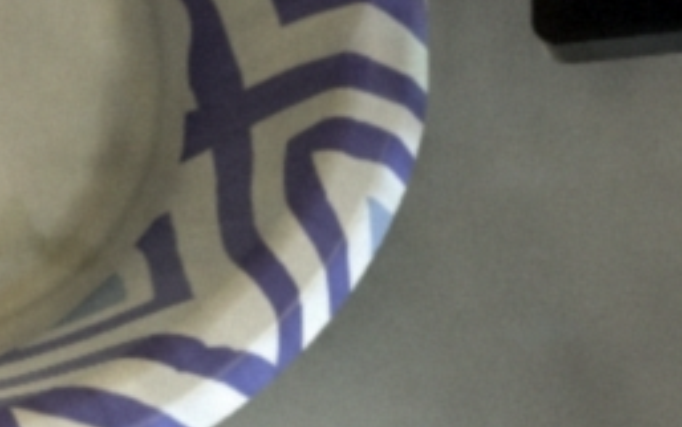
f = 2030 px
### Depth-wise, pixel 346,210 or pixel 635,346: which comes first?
Pretty sure it's pixel 346,210.

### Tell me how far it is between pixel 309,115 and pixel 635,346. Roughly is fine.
They're about 6 centimeters apart.

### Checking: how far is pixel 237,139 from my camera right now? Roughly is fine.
About 26 centimeters.

